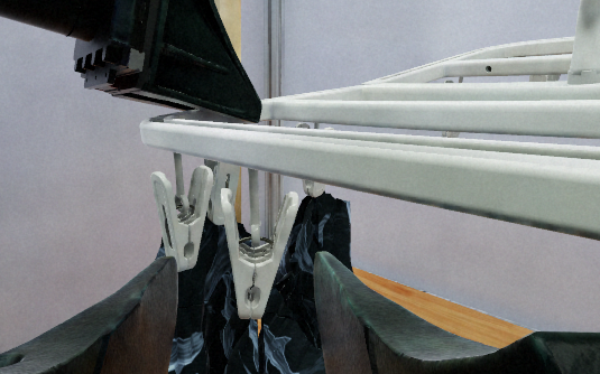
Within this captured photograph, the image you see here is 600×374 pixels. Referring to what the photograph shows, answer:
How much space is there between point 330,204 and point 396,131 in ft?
1.704

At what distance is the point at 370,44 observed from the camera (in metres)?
0.836

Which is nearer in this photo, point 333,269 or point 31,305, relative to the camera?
point 333,269

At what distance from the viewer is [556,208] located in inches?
3.12

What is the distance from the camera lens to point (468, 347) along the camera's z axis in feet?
0.232

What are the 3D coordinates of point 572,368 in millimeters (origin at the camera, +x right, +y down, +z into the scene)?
(19, 13, 33)

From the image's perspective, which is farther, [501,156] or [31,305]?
[31,305]

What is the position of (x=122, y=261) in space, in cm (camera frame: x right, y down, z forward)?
(-28.1, 11.9, 74.3)

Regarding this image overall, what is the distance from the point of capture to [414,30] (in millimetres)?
789

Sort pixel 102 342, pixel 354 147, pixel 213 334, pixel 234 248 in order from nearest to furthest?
pixel 102 342 < pixel 354 147 < pixel 234 248 < pixel 213 334

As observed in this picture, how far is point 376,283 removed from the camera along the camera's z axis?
0.907 metres

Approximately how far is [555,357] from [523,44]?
1.521ft

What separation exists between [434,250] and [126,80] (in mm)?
747

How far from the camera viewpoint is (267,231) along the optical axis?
3.480ft

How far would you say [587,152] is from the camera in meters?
0.085

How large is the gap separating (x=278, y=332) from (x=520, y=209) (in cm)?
25.6

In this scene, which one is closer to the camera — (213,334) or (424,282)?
(213,334)

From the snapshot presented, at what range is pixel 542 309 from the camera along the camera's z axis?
809 millimetres

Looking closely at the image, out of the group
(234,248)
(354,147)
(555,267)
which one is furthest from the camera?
(555,267)

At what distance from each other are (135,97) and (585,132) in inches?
8.91

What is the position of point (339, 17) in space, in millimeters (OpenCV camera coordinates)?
(70, -304, 853)

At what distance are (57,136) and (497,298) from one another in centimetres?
75.5

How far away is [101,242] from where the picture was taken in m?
0.701
